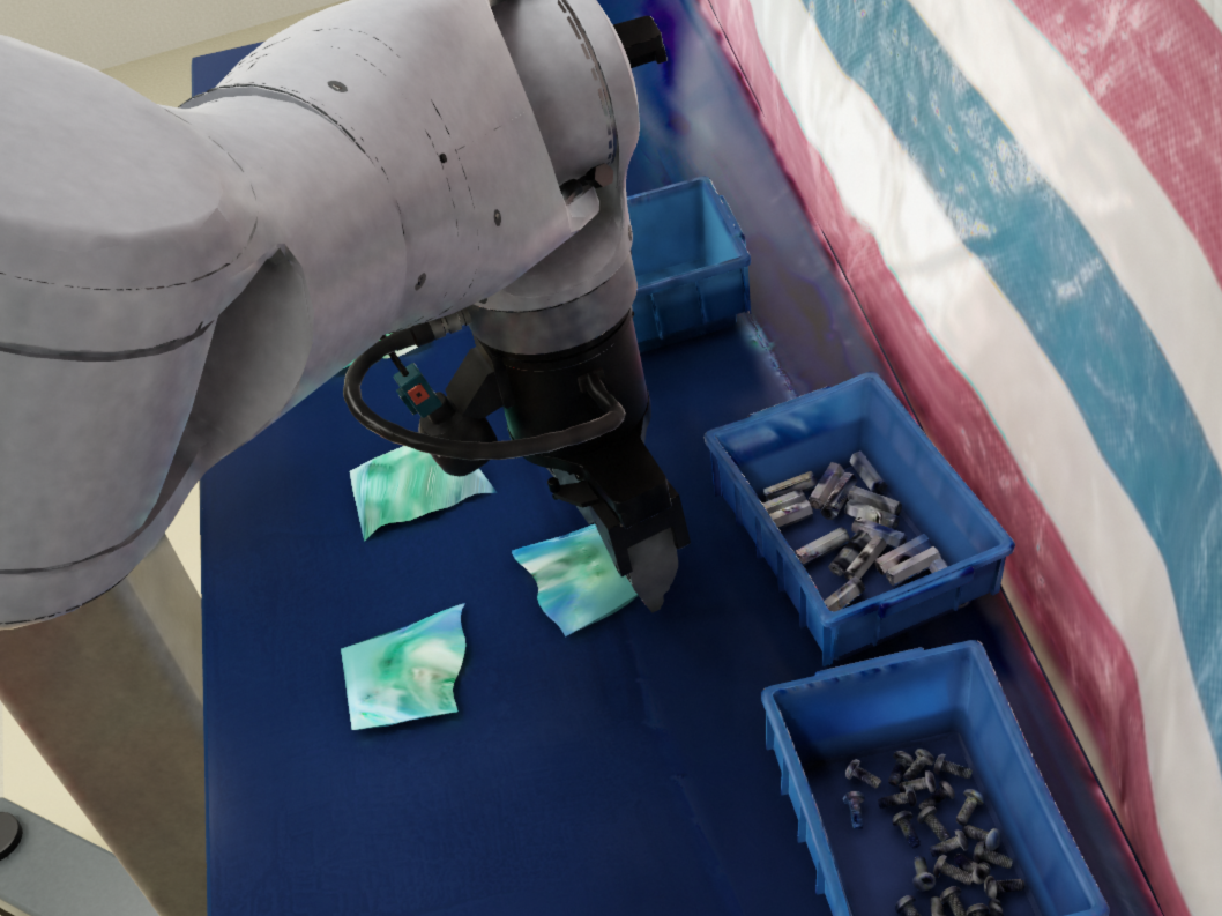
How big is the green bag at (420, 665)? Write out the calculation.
Actual size: about 5.9 cm
Opposite edges: (345, 681), (462, 657)
Size in pixels = sqrt((462 - 345)^2 + (681 - 657)^2) = 119 px
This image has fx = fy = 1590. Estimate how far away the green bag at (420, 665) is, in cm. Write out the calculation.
Depth = focal length * actual size / size in pixels = 1590 * 5.9 / 119 = 78.8 cm
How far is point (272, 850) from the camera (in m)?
0.730
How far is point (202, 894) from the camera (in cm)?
107.0
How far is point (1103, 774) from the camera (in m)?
0.730
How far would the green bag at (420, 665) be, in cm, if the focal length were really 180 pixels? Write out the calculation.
Depth = focal length * actual size / size in pixels = 180 * 5.9 / 119 = 8.9 cm
